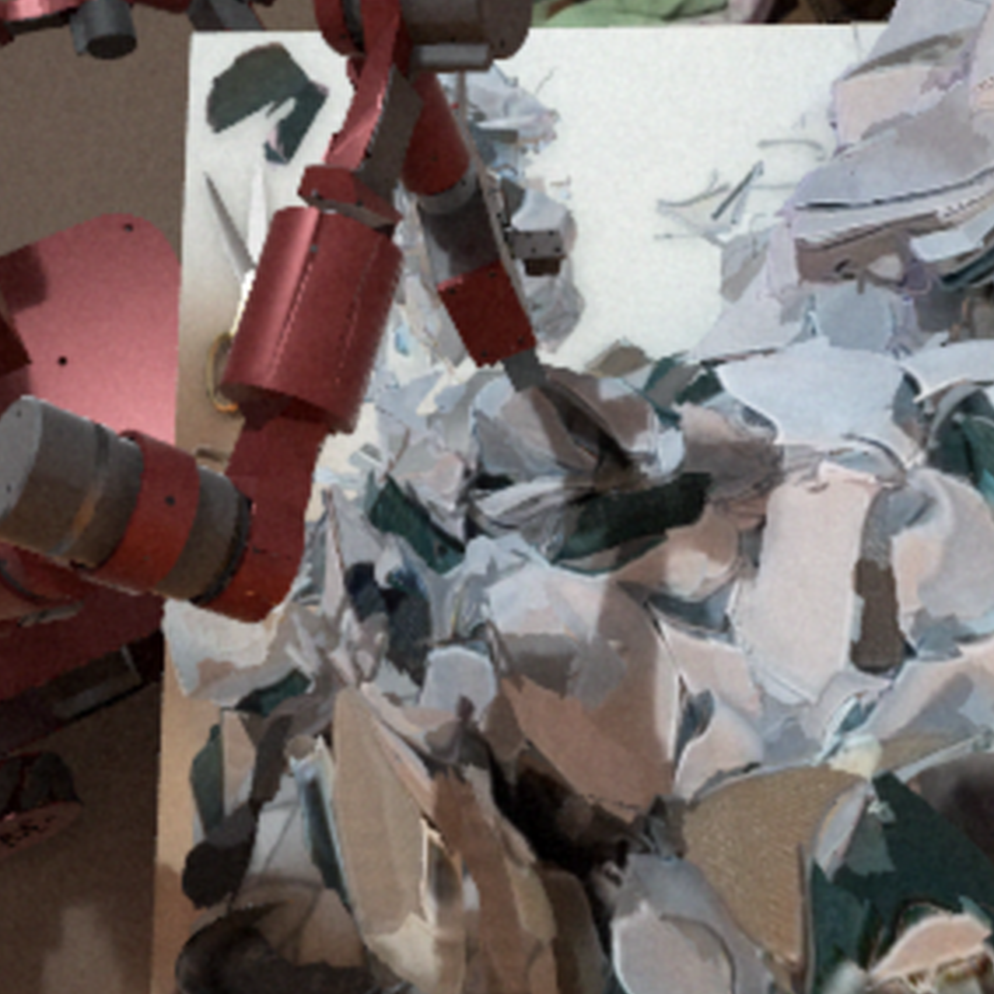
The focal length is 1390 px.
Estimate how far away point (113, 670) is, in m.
1.71
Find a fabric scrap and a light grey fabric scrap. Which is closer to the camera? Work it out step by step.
Fabric scrap: pixel (267, 75), depth ~ 120.3 cm
Light grey fabric scrap: pixel (838, 390), depth ~ 94.9 cm
Comparison: 94.9 < 120.3
Closer: light grey fabric scrap
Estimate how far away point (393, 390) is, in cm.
112.3
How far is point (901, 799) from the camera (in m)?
0.78
